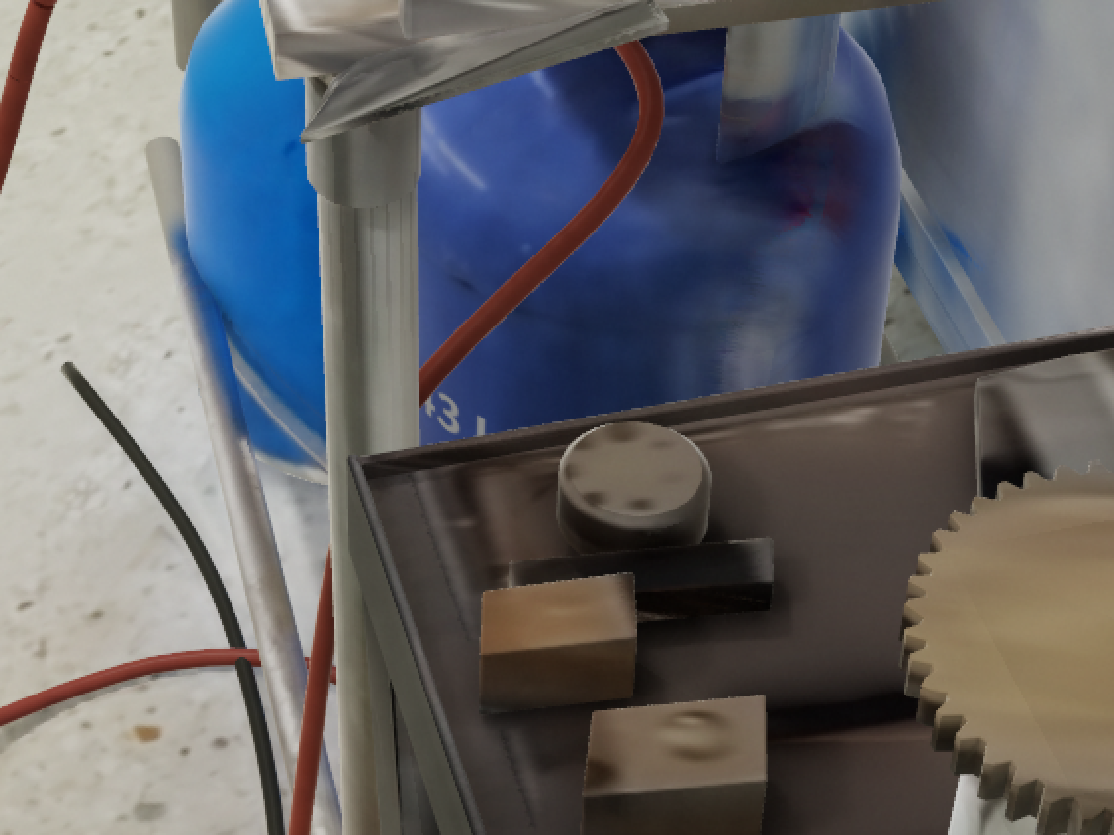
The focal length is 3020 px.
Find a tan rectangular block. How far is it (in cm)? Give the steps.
Pixel: (537, 622)
Edges: (481, 652), (637, 634)
Size in the image = √((637 - 481)² + (652 - 634)²) = 157 px
True size ≈ 5.8 cm
Distance from the camera = focal length × true size / size in the image = 3020 × 5.8 / 157 = 111.6 cm
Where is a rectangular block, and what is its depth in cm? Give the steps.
Pixel: (709, 804)
Edges: (583, 786), (765, 768)
Size in the image = √((765 - 583)² + (786 - 768)²) = 183 px
True size ≈ 6.5 cm
Distance from the camera = focal length × true size / size in the image = 3020 × 6.5 / 183 = 107.3 cm
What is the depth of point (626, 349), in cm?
164.5
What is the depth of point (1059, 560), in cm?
79.2
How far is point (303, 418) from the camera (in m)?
2.283
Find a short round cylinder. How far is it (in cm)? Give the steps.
Pixel: (646, 479)
Edges: (557, 487), (710, 487)
Size in the image = 710 - 557 = 153 px
True size ≈ 5.9 cm
Distance from the camera = focal length × true size / size in the image = 3020 × 5.9 / 153 = 116.5 cm
